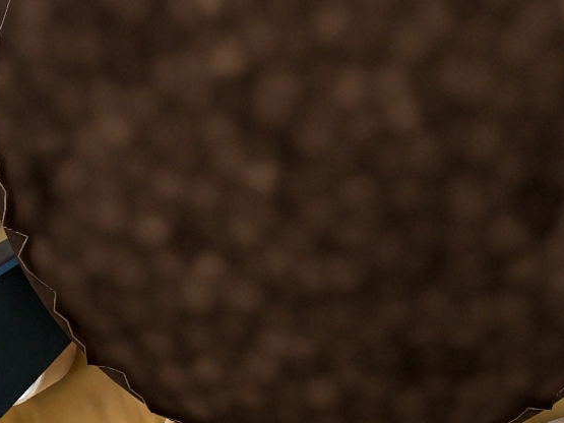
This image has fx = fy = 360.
- Please estimate how far the surface at (563, 395) lies from the surface at (448, 169). (in millimetres)
- roughly 36 millimeters
- depth from camera for the surface at (454, 301)
(in millimetres)
- Its depth is about 44 millimeters.
- Does the surface at (119, 408) sit beyond the 100 millimeters mark from the camera? Yes or no?
- yes
- please estimate depth for the surface at (114, 201)
(in millimetres)
- Looks like 45 millimeters.
- What is the distance between the camera and the surface at (53, 170) (millimetres)?
- Maybe 46 millimeters.
- Distance of the surface at (448, 169) from the lens (millimetres)?
- I'd estimate 41 millimeters.
